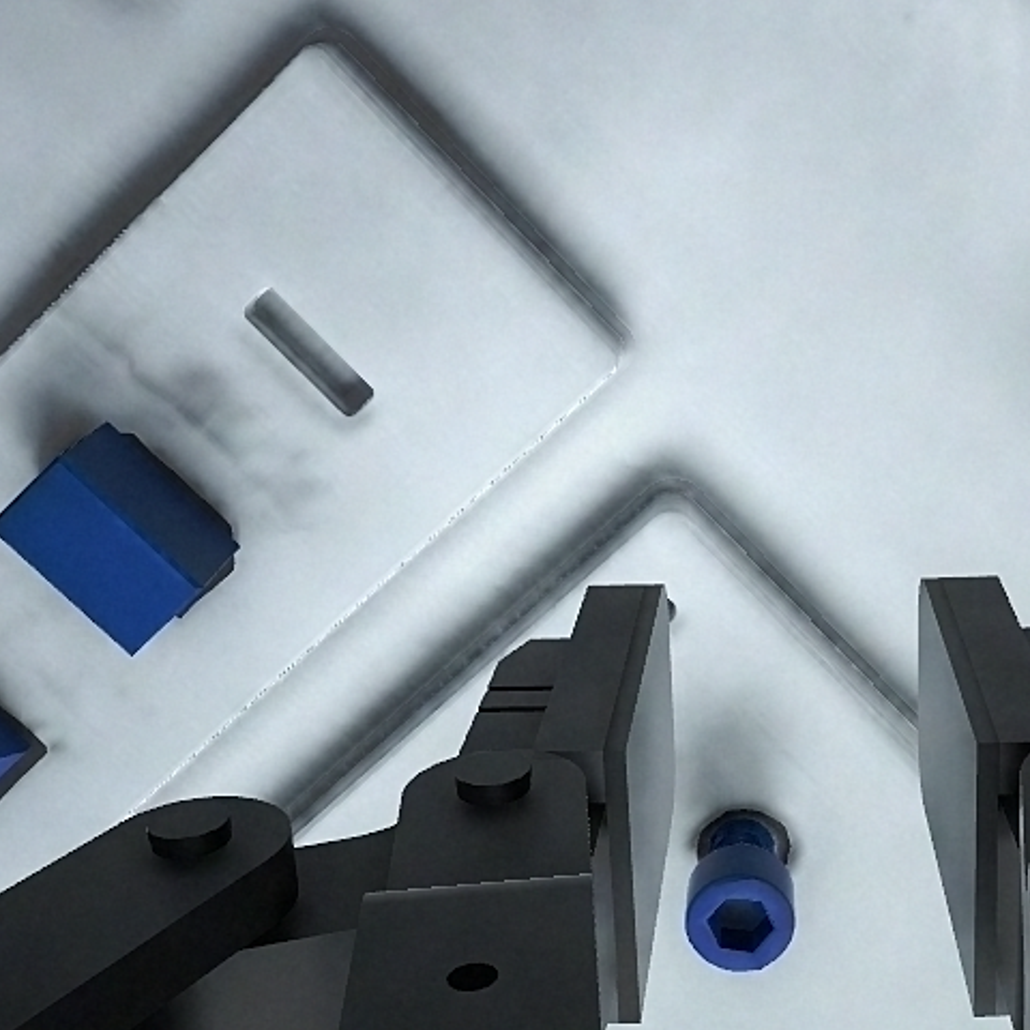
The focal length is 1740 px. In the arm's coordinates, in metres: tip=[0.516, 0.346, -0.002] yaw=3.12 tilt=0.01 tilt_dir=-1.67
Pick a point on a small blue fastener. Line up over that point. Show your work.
Small blue fastener: at (728, 904)
Spot straight below the gripper: (786, 497)
Gap right in the image: about -0.008 m
Gap up in the image: about -0.043 m
Image right, in the arm's axes = (cos(yaw), sin(yaw)) = (cos(3.12), sin(3.12)) = (-1.000, 0.022)
Image up, in the arm's axes = (-sin(yaw), cos(yaw)) = (-0.022, -1.000)
Move = gap right * image right + gap up * image up = -0.008 * (-1.000, 0.022) + (-0.043) * (-0.022, -1.000) = (0.009, 0.043) m
Goal = tip + move = (0.516, 0.346) + (0.009, 0.043) = (0.525, 0.389) m
Length of the move = sqrt(0.009^2 + 0.043^2) = 0.044 m
Lined up already (within 0.02 m)? 0.044 >= 0.02, so no
